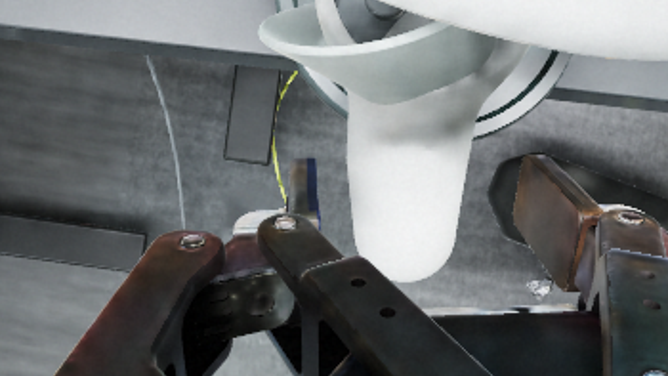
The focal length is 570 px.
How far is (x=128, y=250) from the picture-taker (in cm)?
89.8

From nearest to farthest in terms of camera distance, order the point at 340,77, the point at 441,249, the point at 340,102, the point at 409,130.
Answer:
the point at 340,77
the point at 409,130
the point at 441,249
the point at 340,102

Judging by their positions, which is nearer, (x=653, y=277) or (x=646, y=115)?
(x=653, y=277)

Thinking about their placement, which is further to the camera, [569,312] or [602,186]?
[602,186]

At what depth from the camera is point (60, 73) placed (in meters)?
0.94

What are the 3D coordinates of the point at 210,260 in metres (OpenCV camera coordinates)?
(-0.023, 0.014, 0.107)

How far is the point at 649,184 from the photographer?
100.0 cm

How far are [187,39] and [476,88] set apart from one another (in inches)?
4.84

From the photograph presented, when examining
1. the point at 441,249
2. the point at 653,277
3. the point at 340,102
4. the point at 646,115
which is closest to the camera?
the point at 653,277

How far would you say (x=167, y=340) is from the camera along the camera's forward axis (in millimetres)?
90

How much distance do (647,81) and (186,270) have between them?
203mm

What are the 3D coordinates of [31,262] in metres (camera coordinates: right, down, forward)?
(-0.487, 0.120, 0.923)

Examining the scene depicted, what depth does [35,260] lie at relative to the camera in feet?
3.03

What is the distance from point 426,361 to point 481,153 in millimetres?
940

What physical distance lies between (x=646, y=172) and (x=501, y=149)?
261 millimetres

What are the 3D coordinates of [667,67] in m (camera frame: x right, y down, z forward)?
(0.131, -0.047, 0.228)

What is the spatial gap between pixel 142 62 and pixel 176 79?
0.201 ft

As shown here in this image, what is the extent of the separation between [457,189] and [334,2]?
0.205 feet

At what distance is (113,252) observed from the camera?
0.90 m

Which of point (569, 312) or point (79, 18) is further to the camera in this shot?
point (79, 18)

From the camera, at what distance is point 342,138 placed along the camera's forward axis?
3.168 ft

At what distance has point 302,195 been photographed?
0.14 m

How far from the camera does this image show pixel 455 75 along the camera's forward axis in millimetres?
123
